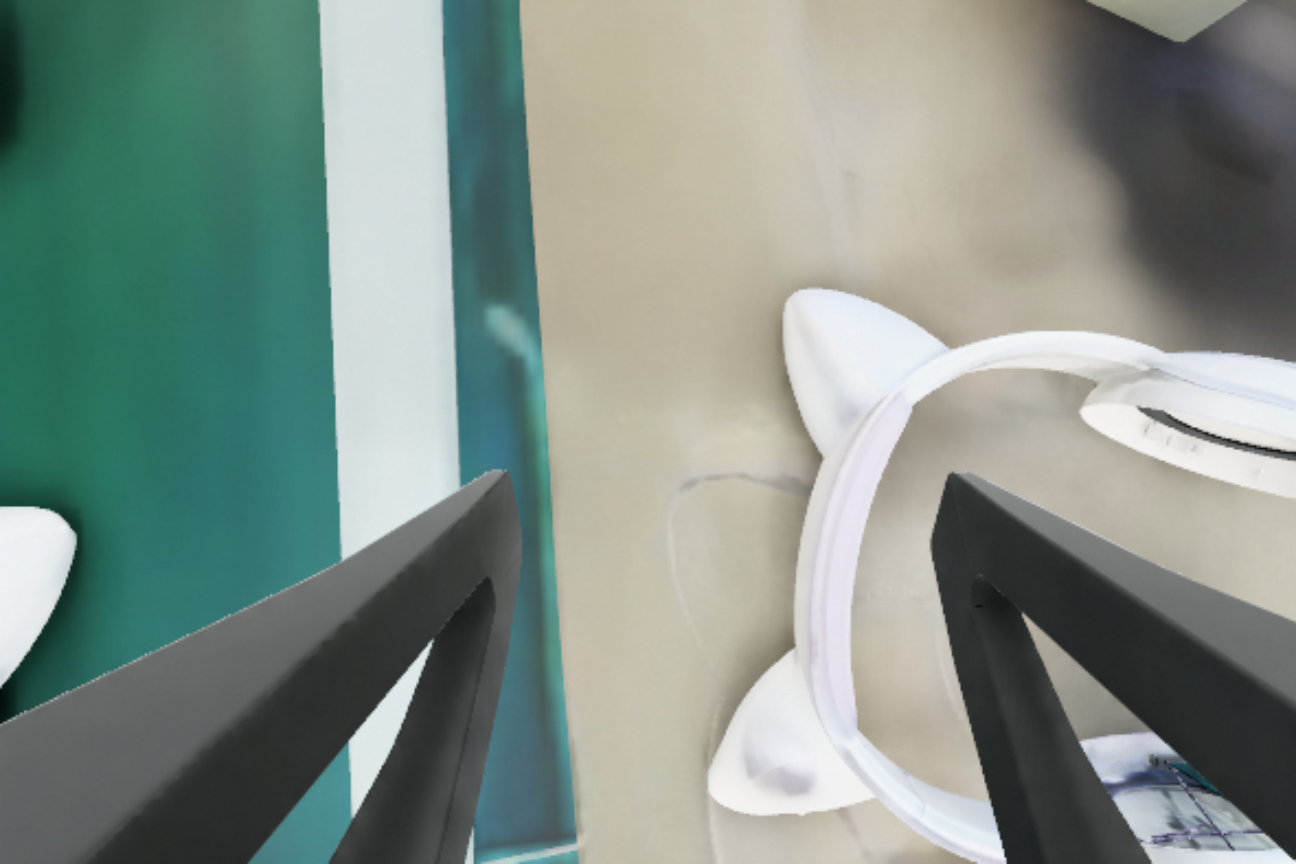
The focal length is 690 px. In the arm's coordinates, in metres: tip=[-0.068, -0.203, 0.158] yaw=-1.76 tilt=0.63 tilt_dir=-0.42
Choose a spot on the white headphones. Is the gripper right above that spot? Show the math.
White headphones: at (770, 731)
Going straight down, the gripper lands at: (639, 469)
Error right in the picture: about 0.039 m
Error up in the picture: about -0.081 m
Picture right, in the arm's axes = (cos(yaw), sin(yaw)) = (cos(-1.76), sin(-1.76)) = (-0.188, -0.982)
Picture up, in the arm's axes = (-sin(yaw), cos(yaw)) = (0.982, -0.188)
Move = error right * picture right + error up * picture up = 0.039 * (-0.188, -0.982) + (-0.081) * (0.982, -0.188) = (-0.087, -0.023) m
Goal = tip + move = (-0.068, -0.203) + (-0.087, -0.023) = (-0.155, -0.226) m
Length of the move = sqrt((-0.087)^2 + (-0.023)^2) = 0.090 m
Lined up (within 0.02 m)? 0.090 >= 0.02, so no
